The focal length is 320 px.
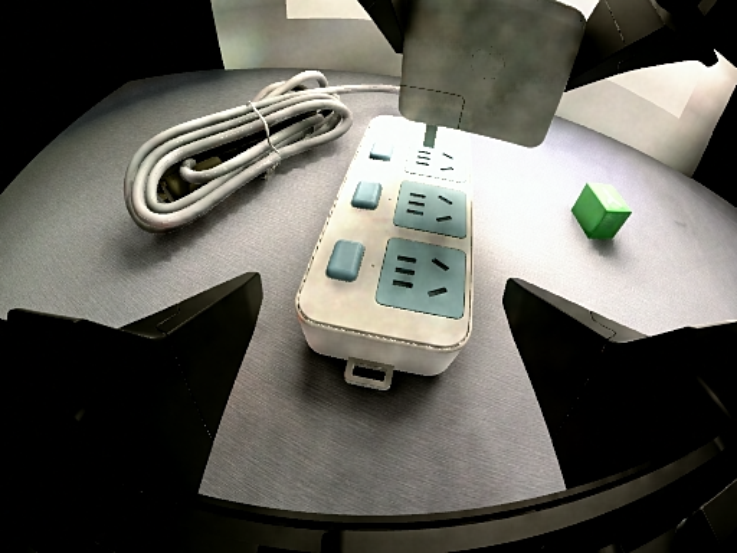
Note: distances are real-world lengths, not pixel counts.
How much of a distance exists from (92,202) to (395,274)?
0.266 metres

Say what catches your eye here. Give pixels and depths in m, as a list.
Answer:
- white plug adapter [478, 65]: 0.111 m
- green cube [599, 209]: 0.176 m
- grey power strip cable [353, 90]: 0.247 m
- coiled power strip cable [271, 133]: 0.220 m
- white power strip [409, 229]: 0.145 m

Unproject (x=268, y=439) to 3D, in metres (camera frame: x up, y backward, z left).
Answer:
(-0.068, -0.118, 0.041)

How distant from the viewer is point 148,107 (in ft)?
1.014

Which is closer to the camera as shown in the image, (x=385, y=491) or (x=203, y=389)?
(x=203, y=389)

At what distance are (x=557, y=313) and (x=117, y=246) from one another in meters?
0.246

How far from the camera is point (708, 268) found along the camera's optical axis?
18.5 centimetres

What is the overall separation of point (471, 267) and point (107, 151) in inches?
14.51

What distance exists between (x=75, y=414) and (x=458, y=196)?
17.0cm

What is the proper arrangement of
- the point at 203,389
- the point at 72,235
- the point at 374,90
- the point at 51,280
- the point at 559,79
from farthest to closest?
the point at 374,90, the point at 72,235, the point at 51,280, the point at 559,79, the point at 203,389

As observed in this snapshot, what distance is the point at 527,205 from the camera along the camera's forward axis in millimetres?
208

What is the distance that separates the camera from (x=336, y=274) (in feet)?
0.416

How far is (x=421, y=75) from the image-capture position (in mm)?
121

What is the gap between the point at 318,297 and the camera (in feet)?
0.404

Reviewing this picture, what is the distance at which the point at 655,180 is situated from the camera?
25.8 cm

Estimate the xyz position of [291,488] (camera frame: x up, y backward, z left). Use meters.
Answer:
(-0.084, -0.107, 0.031)

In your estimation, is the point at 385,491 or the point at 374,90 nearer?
the point at 385,491

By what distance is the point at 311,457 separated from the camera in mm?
116
